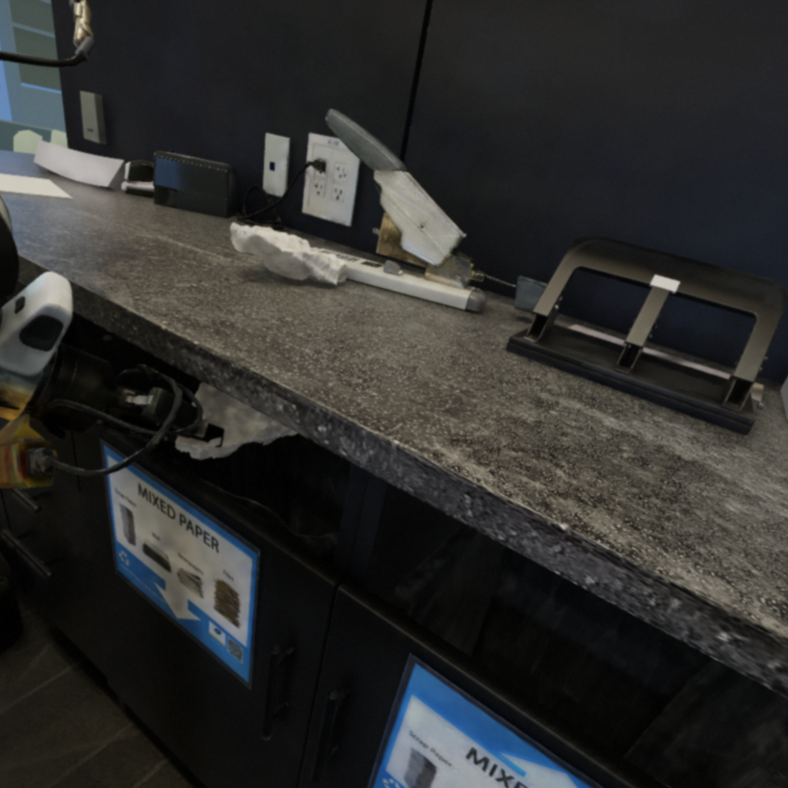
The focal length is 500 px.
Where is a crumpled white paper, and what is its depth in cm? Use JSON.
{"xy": [300, 254], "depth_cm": 66.8}
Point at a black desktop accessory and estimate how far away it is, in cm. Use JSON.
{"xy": [632, 268], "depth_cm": 57.8}
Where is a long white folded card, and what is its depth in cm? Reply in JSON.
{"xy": [89, 166], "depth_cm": 113.0}
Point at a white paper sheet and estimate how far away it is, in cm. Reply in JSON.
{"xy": [24, 181], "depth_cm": 99.4}
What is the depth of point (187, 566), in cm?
62.1
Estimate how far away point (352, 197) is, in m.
1.01
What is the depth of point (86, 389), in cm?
44.5
